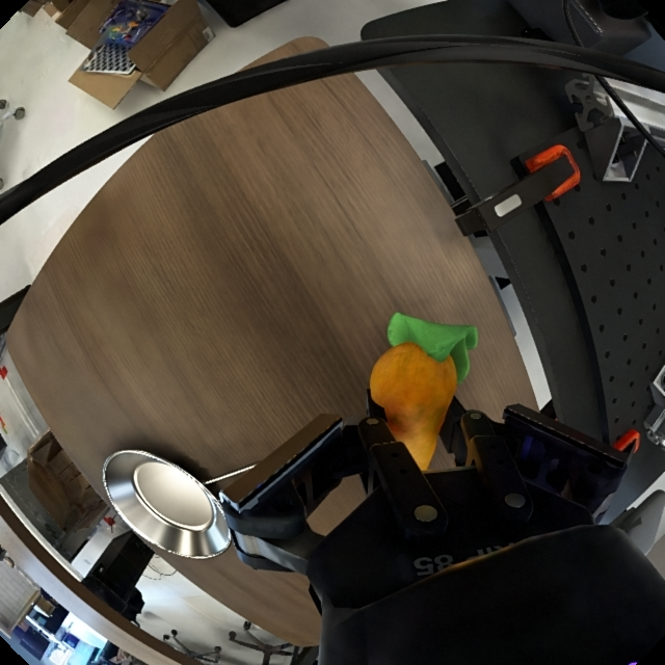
Left/right offset of the silver metal pan at <141, 493> with respect to the end effector? A rough figure will do. Tell me briefly. Answer: Approximately 24 cm left.
Is it an upward or downward move in the gripper's image to point at the silver metal pan at <141, 493>? Tell me briefly. Answer: It has to go down to point at the silver metal pan at <141, 493>.
Give me the range from the camera to the silver metal pan at <141, 493>. A rough figure will do. Tell me briefly. Answer: Its depth is about 24 cm.
